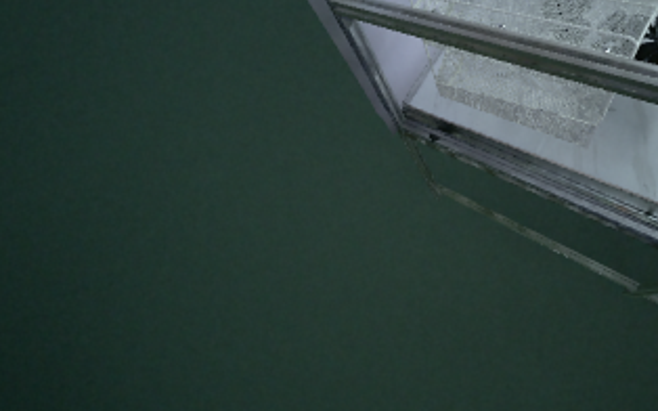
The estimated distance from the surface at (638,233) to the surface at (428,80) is 63.4 cm.
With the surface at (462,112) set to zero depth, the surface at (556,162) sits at -14.1 cm.
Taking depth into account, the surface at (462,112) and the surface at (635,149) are 40.1 cm apart.
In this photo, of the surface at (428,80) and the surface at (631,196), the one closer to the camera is the surface at (631,196).
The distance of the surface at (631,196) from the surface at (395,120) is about 60.0 cm.
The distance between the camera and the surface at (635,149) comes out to 59.1 cm.
